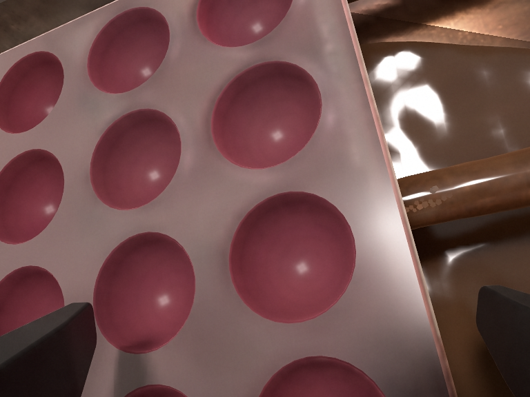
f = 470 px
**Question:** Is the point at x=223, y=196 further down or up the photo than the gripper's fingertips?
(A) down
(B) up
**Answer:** (B)

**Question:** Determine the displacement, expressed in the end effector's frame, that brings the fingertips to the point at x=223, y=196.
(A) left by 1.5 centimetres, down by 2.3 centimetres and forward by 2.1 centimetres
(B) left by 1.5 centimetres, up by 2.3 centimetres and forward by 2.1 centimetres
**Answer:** (B)

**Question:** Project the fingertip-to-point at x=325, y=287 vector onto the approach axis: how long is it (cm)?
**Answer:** 1.3 centimetres

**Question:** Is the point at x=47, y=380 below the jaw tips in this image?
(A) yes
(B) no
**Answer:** (A)

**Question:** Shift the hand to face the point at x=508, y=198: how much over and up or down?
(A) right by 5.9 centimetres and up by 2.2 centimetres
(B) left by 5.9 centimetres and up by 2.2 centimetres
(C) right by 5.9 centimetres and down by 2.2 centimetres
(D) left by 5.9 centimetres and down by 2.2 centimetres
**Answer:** (A)

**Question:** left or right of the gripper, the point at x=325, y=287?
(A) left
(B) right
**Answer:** (B)

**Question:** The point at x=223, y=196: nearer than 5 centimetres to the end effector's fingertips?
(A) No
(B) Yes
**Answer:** (B)

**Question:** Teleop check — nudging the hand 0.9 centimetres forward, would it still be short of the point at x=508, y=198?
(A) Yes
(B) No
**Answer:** (A)

